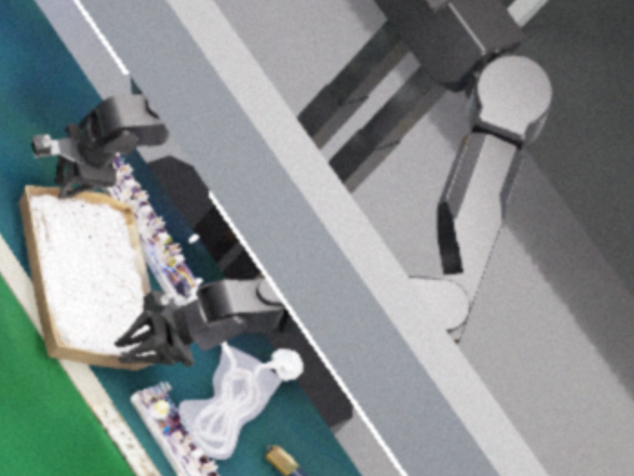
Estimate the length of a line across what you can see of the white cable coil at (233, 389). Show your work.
Physical size ≈ 9.2 cm
Endpoints: (214, 373), (259, 412)
Apparent size = sqrt((259 - 214)^2 + (412 - 373)^2) = 60 px
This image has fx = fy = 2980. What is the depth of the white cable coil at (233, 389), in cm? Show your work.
Distance from the camera = focal length * physical size / apparent size = 2980 * 9.2 / 60 = 456.9 cm
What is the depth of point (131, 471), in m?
4.357
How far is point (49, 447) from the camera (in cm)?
429.8
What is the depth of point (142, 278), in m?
4.560
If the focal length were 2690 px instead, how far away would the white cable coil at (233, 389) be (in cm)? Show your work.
Distance from the camera = focal length * physical size / apparent size = 2690 * 9.2 / 60 = 412.5 cm
